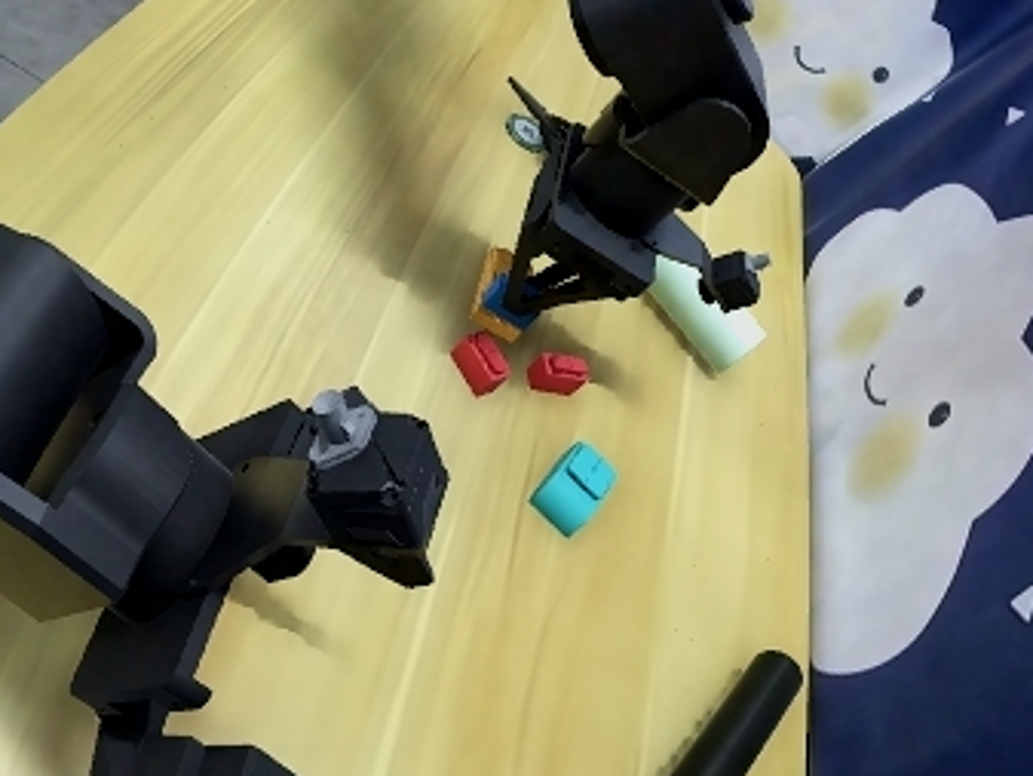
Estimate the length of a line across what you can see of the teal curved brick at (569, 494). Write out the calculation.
Actual span ≈ 5.0 cm
Edge pixels: (548, 521), (600, 456)
Apparent span = sqrt((600 - 548)^2 + (521 - 456)^2) = 83 px
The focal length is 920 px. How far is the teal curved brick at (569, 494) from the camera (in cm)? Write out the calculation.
Depth = focal length * actual span / apparent span = 920 * 5.0 / 83 = 55.4 cm
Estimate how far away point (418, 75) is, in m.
0.641
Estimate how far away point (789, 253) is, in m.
0.894
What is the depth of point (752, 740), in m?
0.484
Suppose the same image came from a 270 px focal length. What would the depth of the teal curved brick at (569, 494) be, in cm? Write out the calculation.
Depth = focal length * actual span / apparent span = 270 * 5.0 / 83 = 16.3 cm
